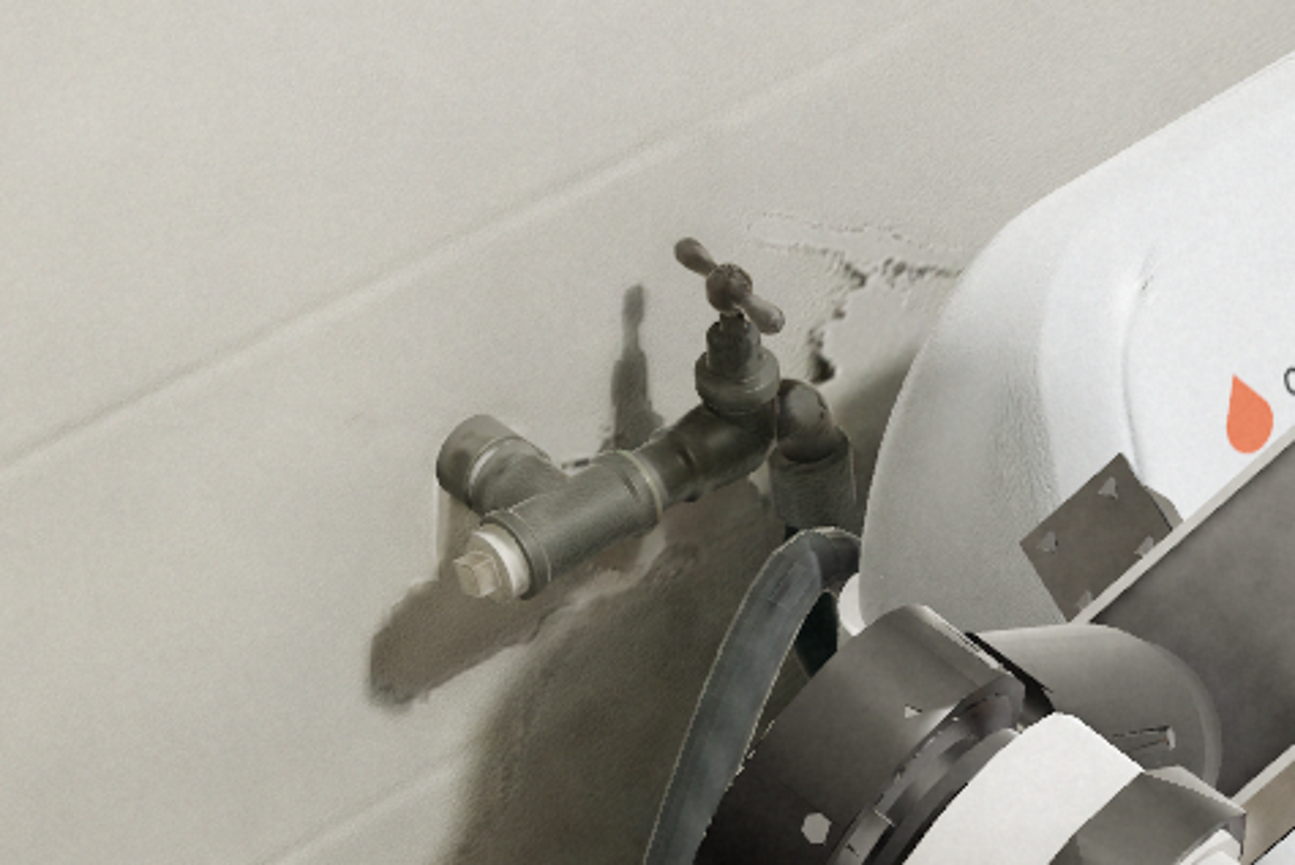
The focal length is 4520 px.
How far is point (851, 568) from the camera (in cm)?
133.2
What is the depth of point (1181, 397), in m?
1.241
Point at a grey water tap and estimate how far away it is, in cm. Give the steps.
Location: (519, 492)
Edge pixels: (455, 498), (831, 407)
Size in pixels = sqrt((831 - 455)**2 + (498 - 407)**2) = 387 px
Actual size ~ 12.3 cm
Depth = focal length * actual size / size in pixels = 4520 * 12.3 / 387 = 143.7 cm
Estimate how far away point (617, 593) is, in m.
1.515
